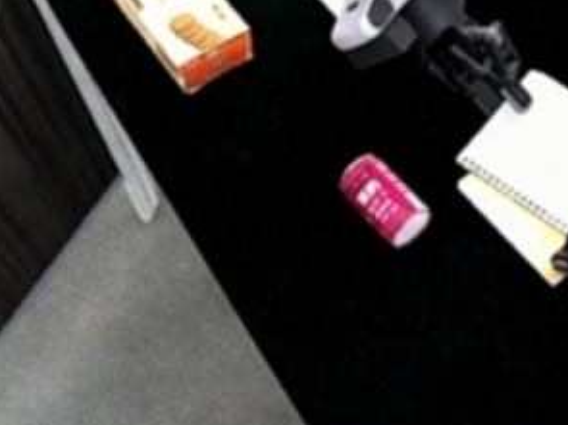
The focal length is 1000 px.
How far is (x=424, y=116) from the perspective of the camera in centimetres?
108.7

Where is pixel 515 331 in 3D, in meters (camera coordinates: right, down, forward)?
(0.227, 0.117, 0.960)

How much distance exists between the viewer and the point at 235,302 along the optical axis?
1.007 m

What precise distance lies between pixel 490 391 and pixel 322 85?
0.393 meters

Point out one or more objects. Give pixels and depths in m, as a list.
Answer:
- snack box [195, 41]: 1.098 m
- pink drink can [409, 216]: 0.975 m

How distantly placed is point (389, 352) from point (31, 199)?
749 millimetres

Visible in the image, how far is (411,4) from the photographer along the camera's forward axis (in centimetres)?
97.3

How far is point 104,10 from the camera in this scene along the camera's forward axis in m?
1.197

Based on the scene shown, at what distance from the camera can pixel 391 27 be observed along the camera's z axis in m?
0.942

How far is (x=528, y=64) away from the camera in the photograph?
1106 mm

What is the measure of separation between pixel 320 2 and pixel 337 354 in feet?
1.419

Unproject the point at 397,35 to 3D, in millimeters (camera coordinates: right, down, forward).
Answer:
(107, -166, 945)

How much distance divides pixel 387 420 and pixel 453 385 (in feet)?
0.235

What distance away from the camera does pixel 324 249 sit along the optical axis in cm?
102.5

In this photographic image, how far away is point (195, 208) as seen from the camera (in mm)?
1062
